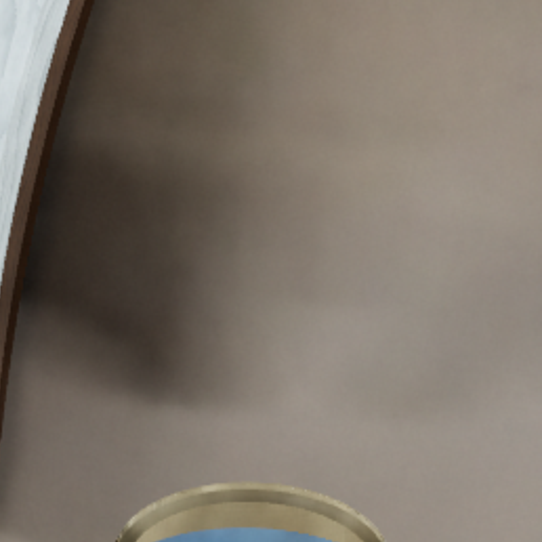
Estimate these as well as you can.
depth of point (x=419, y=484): 21 cm
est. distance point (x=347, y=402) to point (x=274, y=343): 4 cm
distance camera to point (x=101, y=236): 18 cm
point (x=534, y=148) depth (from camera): 18 cm
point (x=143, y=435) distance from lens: 20 cm
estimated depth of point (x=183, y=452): 20 cm
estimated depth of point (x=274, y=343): 19 cm
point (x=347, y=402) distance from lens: 20 cm
